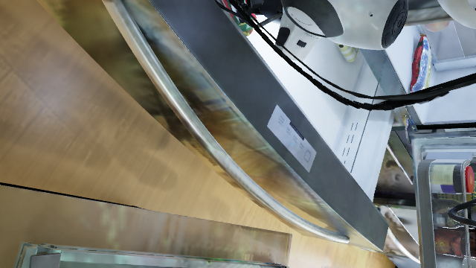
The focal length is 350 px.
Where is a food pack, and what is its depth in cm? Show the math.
Pixel: (418, 62)
Edge pixels: (412, 62), (430, 64)
Span in the image = √((430 − 412)² + (64 − 62)²) = 18 px
Actual span ≈ 4.9 cm
Depth = focal length × actual span ÷ span in the image = 350 × 4.9 ÷ 18 = 95.3 cm
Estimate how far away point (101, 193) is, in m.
1.234
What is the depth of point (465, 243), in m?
0.791
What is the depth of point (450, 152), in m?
0.877
